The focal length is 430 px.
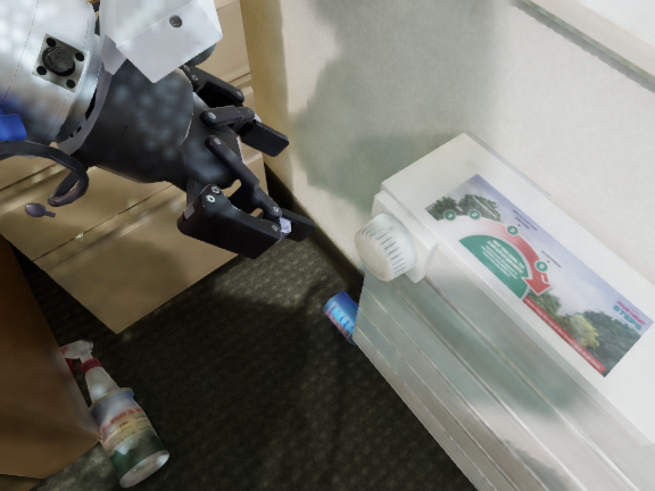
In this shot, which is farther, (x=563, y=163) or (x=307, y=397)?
(x=307, y=397)

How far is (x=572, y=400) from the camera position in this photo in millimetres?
361

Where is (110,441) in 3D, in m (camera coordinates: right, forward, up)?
(-0.383, 0.788, -0.348)

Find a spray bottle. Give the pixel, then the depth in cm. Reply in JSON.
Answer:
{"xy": [133, 433], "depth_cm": 79.5}

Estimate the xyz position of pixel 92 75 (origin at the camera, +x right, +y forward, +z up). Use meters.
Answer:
(-0.116, 0.221, 0.084)

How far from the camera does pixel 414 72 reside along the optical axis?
49.7 centimetres

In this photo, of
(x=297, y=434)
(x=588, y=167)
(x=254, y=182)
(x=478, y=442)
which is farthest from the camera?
(x=297, y=434)

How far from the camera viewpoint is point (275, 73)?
2.588 ft

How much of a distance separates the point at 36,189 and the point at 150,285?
323 mm

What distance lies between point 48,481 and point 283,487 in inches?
16.97

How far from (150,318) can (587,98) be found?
3.048 ft

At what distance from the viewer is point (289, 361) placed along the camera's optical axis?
947mm

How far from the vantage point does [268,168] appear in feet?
3.58

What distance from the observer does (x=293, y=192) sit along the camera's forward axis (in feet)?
3.42

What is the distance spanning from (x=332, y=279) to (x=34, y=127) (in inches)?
34.24

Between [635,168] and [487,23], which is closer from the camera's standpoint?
[635,168]

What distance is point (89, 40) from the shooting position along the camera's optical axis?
0.21 metres

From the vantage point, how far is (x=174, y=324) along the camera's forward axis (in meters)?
0.98

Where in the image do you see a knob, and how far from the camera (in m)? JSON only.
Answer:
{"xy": [380, 258], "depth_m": 0.416}
